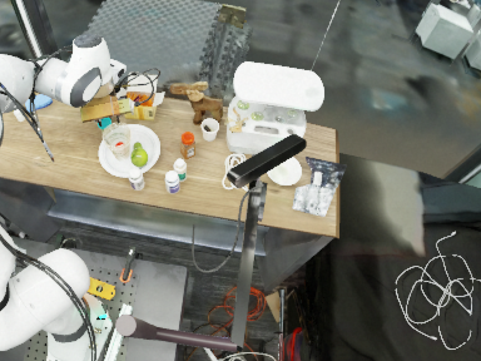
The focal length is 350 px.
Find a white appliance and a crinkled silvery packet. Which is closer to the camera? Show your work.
White appliance: pixel (287, 93), depth ~ 97.3 cm
Crinkled silvery packet: pixel (318, 199), depth ~ 118.1 cm
Depths: 97.3 < 118.1
Closer: white appliance
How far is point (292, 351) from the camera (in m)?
1.661
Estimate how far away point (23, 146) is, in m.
1.166
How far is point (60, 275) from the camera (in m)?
0.550
